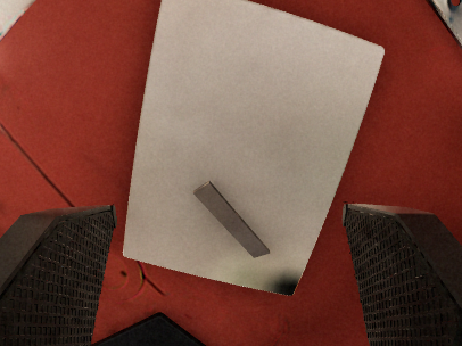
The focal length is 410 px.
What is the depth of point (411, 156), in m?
0.122
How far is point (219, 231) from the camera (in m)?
0.126
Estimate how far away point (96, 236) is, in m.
0.076
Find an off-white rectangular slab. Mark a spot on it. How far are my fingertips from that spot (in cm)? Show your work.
Where the fingertips would meet: at (235, 214), depth: about 9.1 cm
Off-white rectangular slab: at (285, 83), depth: about 11.0 cm
Ahead = object depth - fingertip depth = 11.0 - 9.1 = 1.9 cm
Right of the fingertips: about 1.4 cm
Down from the fingertips: about -3.3 cm
Straight-line distance = sqrt(ahead^2 + right^2 + down^2) = sqrt(1.9^2 + 1.4^2 + (-3.3)^2) = 4.1 cm
